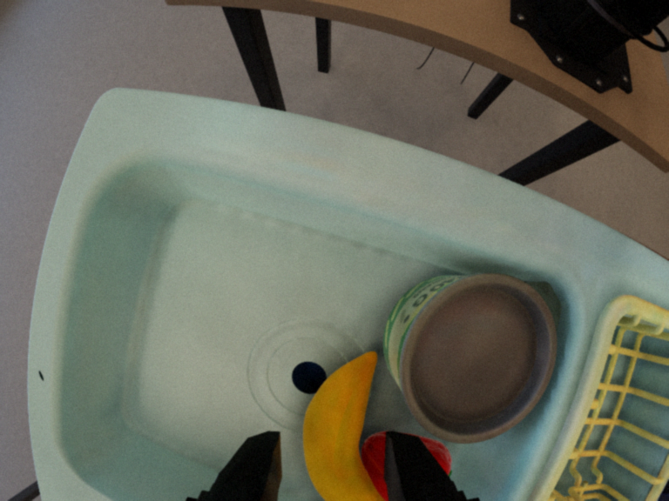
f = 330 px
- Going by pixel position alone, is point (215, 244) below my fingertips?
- no
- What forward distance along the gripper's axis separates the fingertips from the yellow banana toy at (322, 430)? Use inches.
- 0.4 inches
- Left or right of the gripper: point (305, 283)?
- left
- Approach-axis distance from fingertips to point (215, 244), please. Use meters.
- 0.051 meters
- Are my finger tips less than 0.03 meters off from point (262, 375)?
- no
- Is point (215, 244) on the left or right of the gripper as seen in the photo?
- left
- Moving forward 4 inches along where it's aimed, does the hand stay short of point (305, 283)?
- no
